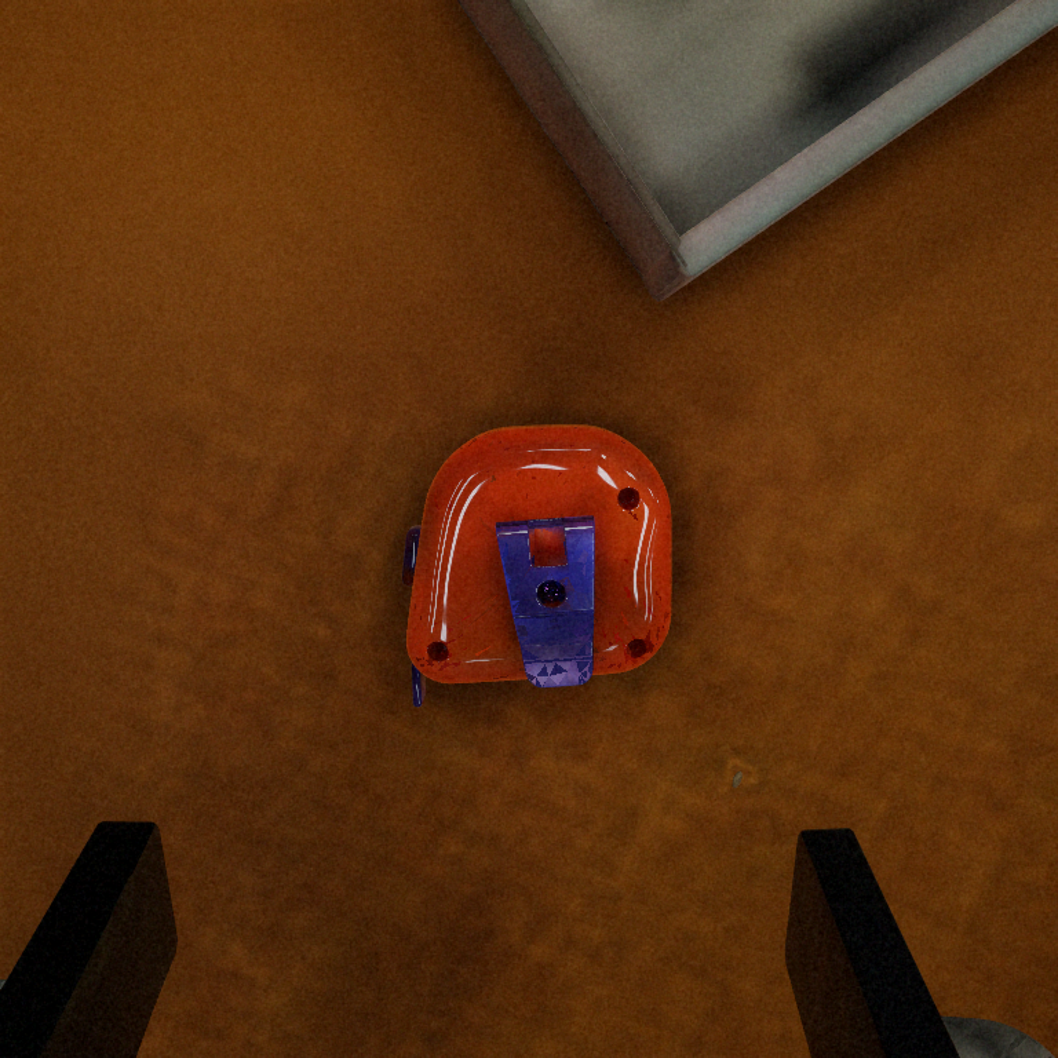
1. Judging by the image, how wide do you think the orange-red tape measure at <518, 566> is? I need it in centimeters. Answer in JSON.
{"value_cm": 5.8}
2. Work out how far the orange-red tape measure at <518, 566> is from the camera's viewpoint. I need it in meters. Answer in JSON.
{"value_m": 0.198}
